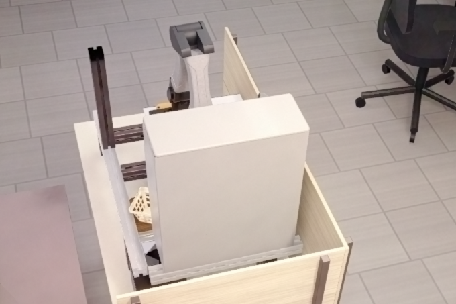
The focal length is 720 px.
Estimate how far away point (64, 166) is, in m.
3.474
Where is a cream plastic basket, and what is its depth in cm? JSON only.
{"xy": [147, 219], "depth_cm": 212.8}
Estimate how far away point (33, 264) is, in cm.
215.3
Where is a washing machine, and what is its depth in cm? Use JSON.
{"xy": [220, 175], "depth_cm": 174.6}
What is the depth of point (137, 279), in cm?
198.9
